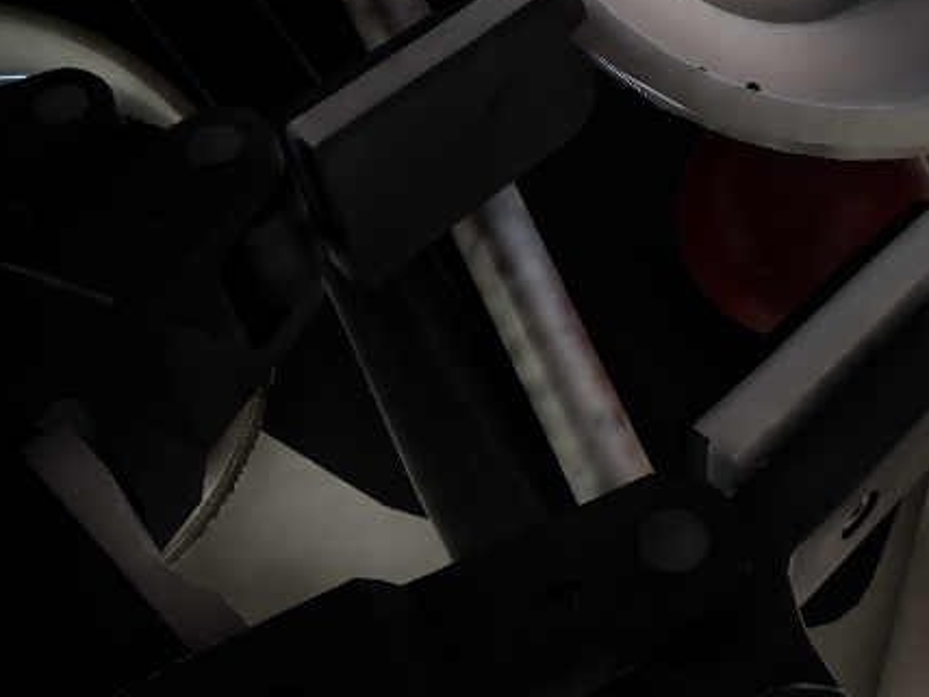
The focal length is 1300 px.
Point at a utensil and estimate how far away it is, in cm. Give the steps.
Pixel: (582, 435)
Edges: (512, 360), (583, 327)
Size in the image = √((583 − 512)² + (360 − 327)²) = 78 px
Physical size ≈ 1.0 cm
Depth = focal length × physical size ÷ size in the image = 1300 × 1.0 ÷ 78 = 16.7 cm
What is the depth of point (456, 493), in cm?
17.7
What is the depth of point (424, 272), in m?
0.18
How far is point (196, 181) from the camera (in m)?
0.12
